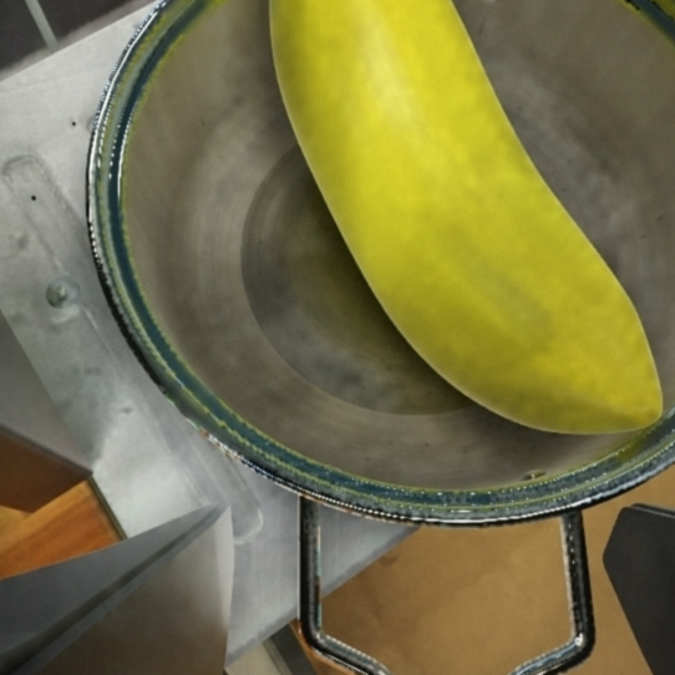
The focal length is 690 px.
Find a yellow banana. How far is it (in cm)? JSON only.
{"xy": [412, 166], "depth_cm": 9.8}
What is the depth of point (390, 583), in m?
0.203
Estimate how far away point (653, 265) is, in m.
0.119
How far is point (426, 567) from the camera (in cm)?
20.5
